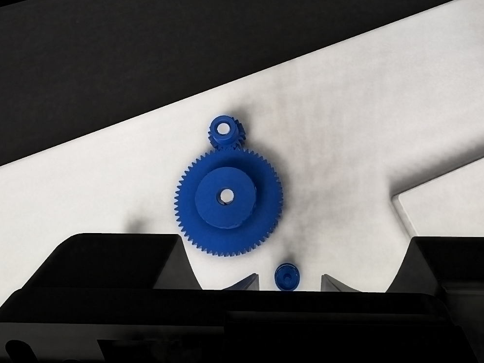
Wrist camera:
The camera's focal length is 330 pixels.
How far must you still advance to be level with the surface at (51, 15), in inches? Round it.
6 in
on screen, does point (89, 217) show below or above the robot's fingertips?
above
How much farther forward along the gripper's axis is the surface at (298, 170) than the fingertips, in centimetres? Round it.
6 cm
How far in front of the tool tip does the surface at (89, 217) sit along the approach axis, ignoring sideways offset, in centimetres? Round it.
4 cm
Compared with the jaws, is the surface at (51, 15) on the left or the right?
left
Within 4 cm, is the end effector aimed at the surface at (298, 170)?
yes
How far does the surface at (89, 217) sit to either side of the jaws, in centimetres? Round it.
12 cm left
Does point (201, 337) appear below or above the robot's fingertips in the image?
below
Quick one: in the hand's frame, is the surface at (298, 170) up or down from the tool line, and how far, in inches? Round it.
1 in up
